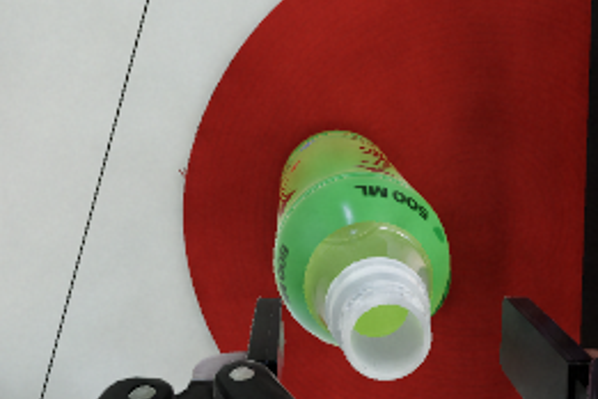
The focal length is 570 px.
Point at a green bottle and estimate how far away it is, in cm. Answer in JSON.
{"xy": [367, 232], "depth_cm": 19.0}
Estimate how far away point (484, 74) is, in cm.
35.1
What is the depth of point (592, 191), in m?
0.332
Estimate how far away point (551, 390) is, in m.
0.131
